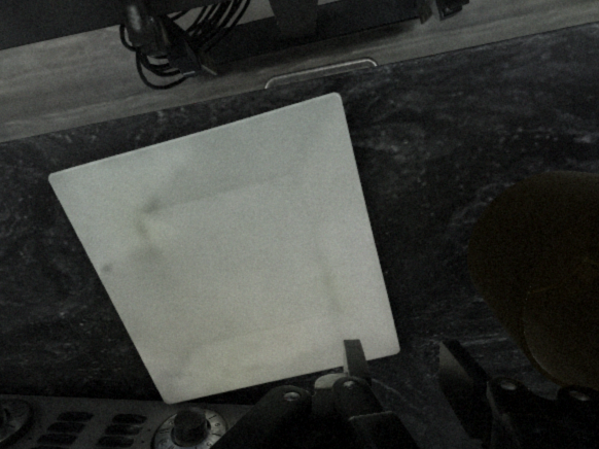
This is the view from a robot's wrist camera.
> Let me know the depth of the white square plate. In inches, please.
9.9
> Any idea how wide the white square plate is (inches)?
7.2
